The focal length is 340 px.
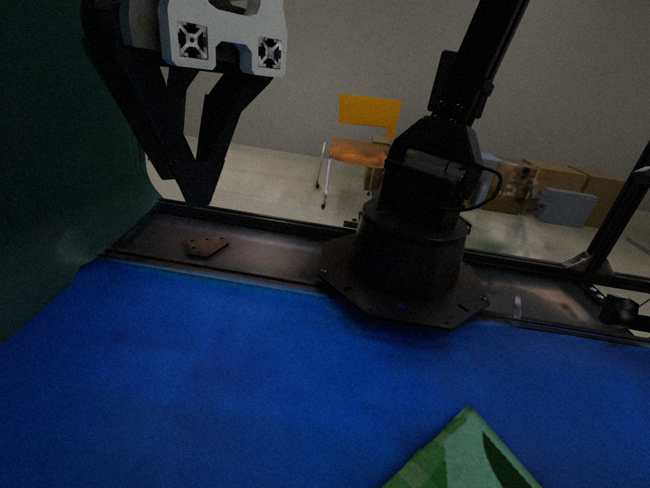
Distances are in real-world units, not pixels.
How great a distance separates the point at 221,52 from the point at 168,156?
0.054 m

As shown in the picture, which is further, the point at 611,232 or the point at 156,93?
the point at 611,232

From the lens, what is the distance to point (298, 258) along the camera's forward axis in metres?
0.485

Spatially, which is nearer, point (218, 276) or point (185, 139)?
point (185, 139)

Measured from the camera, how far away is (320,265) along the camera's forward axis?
0.410m

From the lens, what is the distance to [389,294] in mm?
371

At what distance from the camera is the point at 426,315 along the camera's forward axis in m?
0.348

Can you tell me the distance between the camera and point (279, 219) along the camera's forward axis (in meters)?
0.542

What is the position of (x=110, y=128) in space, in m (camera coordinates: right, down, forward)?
(-0.284, -0.153, 0.443)

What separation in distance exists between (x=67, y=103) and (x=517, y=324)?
0.559 metres

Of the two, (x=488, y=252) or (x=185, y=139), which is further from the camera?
(x=488, y=252)

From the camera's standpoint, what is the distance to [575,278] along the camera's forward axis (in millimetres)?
531

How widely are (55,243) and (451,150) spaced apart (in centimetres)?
43.4

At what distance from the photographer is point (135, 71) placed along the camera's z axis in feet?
0.405

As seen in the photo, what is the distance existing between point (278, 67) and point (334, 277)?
280 mm

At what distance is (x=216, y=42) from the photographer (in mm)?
116

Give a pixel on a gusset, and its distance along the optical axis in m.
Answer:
(205, 246), 0.466 m

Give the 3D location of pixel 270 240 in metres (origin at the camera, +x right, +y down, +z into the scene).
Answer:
(-0.085, -0.005, 0.520)
